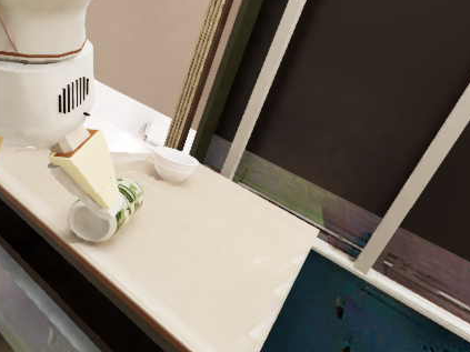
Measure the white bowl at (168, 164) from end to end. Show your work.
Actual span ≈ 10.6 cm
Opposite edges: (153, 158), (193, 171)
Span in pixels = sqrt((193 - 153)^2 + (171 - 158)^2) = 42 px
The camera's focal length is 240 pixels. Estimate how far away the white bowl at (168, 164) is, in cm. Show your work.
Depth = focal length * actual span / span in pixels = 240 * 10.6 / 42 = 60.6 cm
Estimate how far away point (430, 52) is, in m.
0.745
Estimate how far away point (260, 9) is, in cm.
93.2
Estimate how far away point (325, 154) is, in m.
0.901
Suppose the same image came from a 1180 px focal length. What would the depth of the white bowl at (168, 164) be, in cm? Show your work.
Depth = focal length * actual span / span in pixels = 1180 * 10.6 / 42 = 297.8 cm
